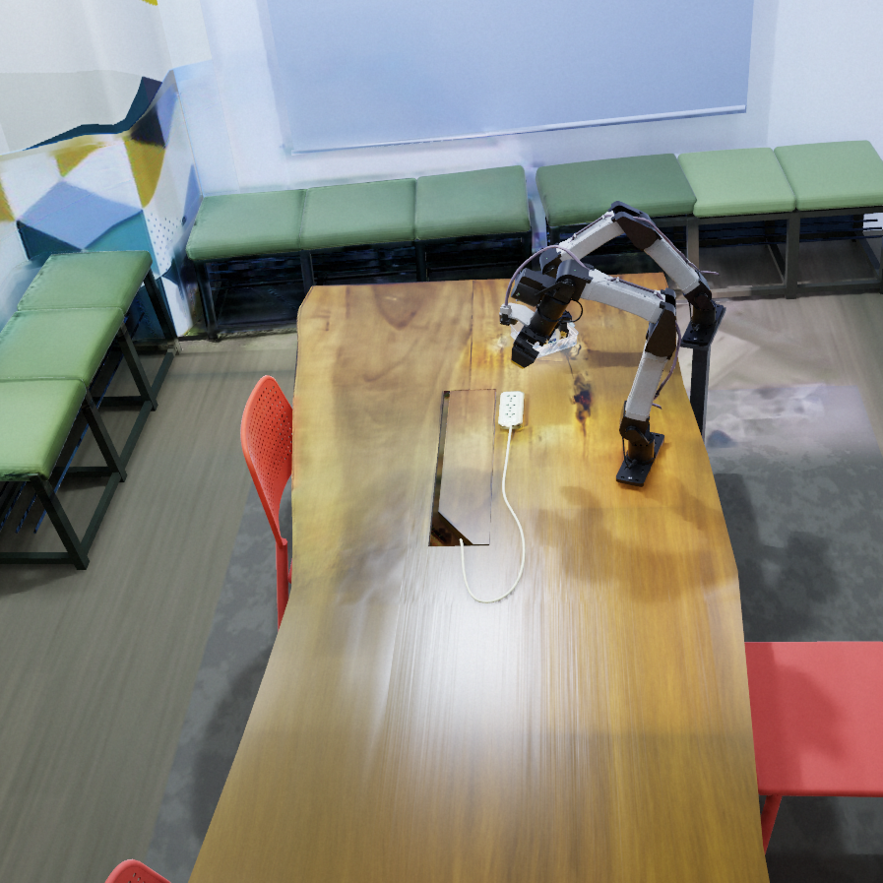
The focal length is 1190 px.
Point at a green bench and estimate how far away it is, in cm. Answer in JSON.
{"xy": [482, 228], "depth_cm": 460.6}
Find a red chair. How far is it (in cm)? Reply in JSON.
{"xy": [259, 430], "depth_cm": 318.1}
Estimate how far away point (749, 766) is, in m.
2.22
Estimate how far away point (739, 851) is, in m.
2.08
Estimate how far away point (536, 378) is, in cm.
325.0
